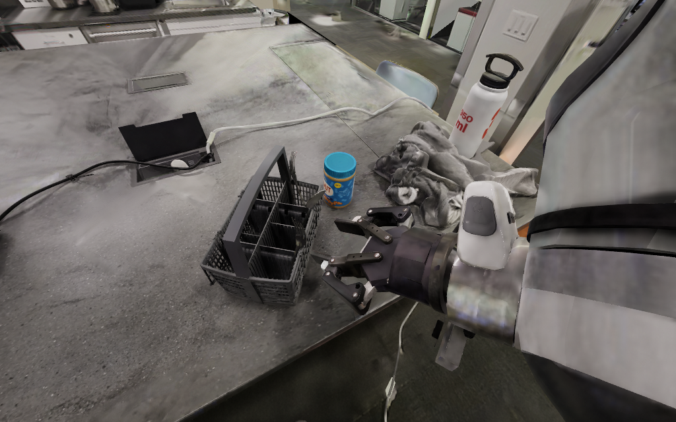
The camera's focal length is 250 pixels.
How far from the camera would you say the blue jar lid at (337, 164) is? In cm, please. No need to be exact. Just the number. 55
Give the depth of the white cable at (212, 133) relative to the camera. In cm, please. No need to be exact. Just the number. 76
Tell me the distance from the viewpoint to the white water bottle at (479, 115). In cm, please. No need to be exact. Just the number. 67
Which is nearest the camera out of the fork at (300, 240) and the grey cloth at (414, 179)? fork
